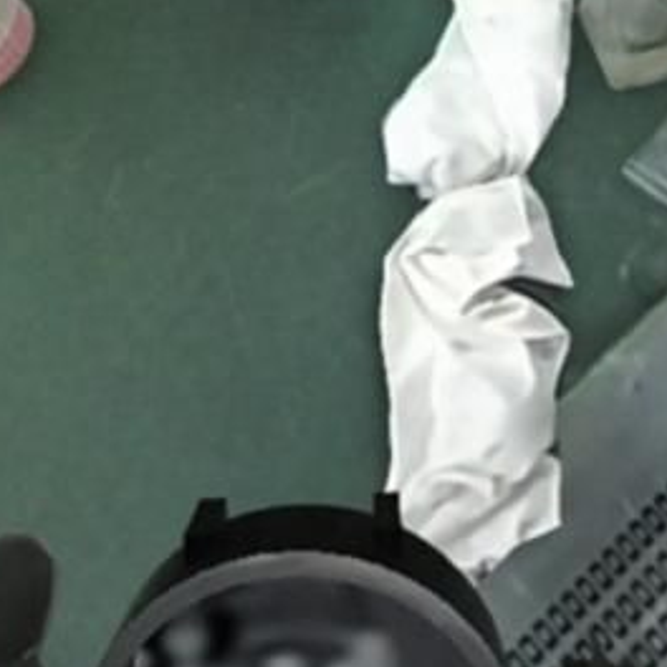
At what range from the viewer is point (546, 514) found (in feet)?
0.763

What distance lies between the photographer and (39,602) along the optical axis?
0.195 ft

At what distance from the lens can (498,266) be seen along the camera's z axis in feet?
0.799

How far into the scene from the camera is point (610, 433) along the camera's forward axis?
24.6 centimetres

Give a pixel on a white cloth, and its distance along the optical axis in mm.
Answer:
(486, 274), 242 mm

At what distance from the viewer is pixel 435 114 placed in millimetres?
259

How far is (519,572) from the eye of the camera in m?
0.244

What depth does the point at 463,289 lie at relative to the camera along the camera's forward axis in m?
0.241

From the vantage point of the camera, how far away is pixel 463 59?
26.7 cm
